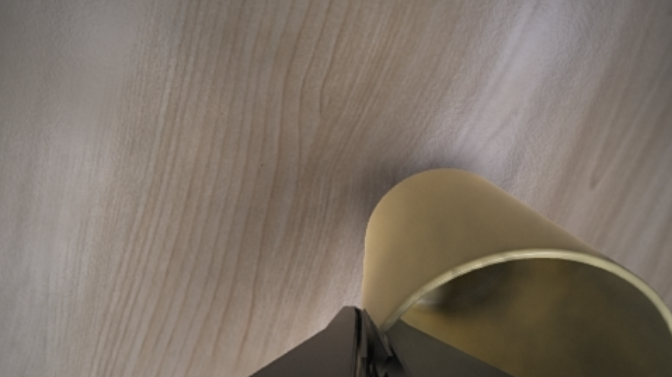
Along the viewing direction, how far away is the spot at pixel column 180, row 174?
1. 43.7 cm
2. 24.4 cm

2

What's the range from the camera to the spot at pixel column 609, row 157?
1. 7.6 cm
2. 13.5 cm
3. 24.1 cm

3

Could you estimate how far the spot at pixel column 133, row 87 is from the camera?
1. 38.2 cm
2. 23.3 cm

2

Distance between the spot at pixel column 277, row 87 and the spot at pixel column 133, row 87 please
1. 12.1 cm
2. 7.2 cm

2

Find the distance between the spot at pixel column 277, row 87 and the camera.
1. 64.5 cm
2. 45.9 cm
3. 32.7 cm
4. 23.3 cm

4

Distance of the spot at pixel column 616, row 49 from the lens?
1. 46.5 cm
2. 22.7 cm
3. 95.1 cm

2

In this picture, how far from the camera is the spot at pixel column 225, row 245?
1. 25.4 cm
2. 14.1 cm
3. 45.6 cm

1

